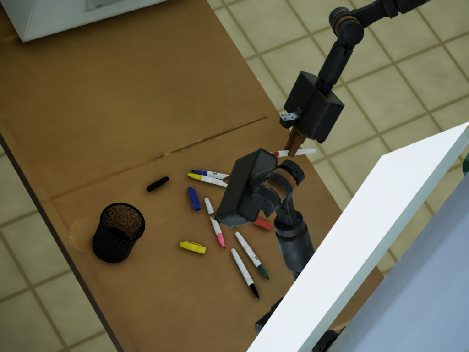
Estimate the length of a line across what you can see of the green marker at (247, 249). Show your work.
Physical span ≈ 12.2 cm
Edge pixels: (236, 232), (268, 279)
Span in pixels = √((268 − 236)² + (279 − 232)²) = 57 px
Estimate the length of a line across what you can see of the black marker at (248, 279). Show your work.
Physical span ≈ 12.2 cm
Edge pixels: (232, 248), (259, 299)
Span in pixels = √((259 − 232)² + (299 − 248)²) = 58 px
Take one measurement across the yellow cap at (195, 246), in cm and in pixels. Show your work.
Physical span ≈ 5.4 cm
Edge pixels: (180, 242), (205, 250)
Span in pixels = √((205 − 180)² + (250 − 242)²) = 26 px
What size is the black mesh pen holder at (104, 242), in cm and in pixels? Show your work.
Physical span ≈ 13.2 cm
Edge pixels: (99, 258), (133, 206)
Span in pixels = √((133 − 99)² + (258 − 206)²) = 62 px
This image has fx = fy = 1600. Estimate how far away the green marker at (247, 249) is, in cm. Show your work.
Depth = focal length × physical span / span in pixels = 1600 × 12.2 / 57 = 342.5 cm
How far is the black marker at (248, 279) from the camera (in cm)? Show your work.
Depth = focal length × physical span / span in pixels = 1600 × 12.2 / 58 = 336.6 cm
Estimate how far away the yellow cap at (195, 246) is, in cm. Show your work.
Depth = focal length × physical span / span in pixels = 1600 × 5.4 / 26 = 332.3 cm
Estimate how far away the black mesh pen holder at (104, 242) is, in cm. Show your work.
Depth = focal length × physical span / span in pixels = 1600 × 13.2 / 62 = 340.6 cm
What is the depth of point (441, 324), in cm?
219.1
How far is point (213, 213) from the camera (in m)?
3.15
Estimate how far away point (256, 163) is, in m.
3.06
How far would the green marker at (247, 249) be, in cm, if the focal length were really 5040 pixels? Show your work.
Depth = focal length × physical span / span in pixels = 5040 × 12.2 / 57 = 1078.7 cm
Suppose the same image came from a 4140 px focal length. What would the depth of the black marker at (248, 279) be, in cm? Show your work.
Depth = focal length × physical span / span in pixels = 4140 × 12.2 / 58 = 870.8 cm
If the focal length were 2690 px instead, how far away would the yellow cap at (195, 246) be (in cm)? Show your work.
Depth = focal length × physical span / span in pixels = 2690 × 5.4 / 26 = 558.7 cm
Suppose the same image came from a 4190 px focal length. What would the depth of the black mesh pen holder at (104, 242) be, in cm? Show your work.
Depth = focal length × physical span / span in pixels = 4190 × 13.2 / 62 = 892.1 cm
